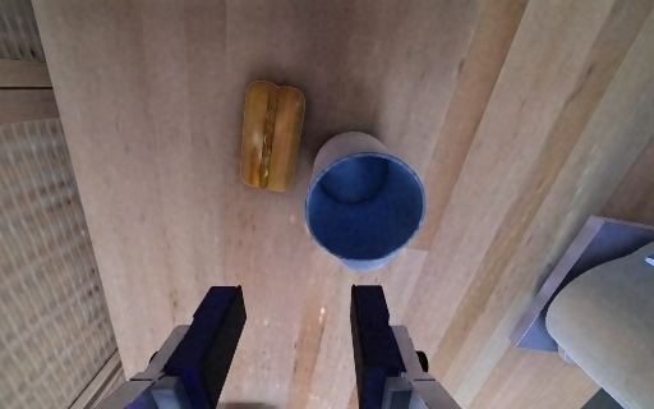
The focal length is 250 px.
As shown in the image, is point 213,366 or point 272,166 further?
point 272,166

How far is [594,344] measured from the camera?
26.1cm

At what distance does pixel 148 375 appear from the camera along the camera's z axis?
6.8cm

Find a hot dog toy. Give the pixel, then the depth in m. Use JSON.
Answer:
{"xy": [276, 125], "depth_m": 0.215}

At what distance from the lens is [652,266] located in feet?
0.83

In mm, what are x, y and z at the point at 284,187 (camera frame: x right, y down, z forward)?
(-41, -16, 240)

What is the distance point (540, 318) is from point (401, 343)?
371 mm

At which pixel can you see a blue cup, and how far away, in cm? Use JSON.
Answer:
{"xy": [355, 220], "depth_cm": 23.5}

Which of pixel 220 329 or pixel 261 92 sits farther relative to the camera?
pixel 261 92

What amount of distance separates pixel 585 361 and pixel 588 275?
0.10 m

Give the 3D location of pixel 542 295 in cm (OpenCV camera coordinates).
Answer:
(27.5, 11.7, 32.1)

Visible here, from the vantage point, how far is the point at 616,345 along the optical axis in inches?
9.58

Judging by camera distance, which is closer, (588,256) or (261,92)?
(261,92)

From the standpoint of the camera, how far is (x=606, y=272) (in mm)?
270

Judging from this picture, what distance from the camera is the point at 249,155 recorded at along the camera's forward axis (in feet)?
0.74

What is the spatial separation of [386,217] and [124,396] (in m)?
0.19

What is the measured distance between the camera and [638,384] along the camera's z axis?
0.23m

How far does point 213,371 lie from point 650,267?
0.40 metres

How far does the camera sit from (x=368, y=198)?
26.7 centimetres
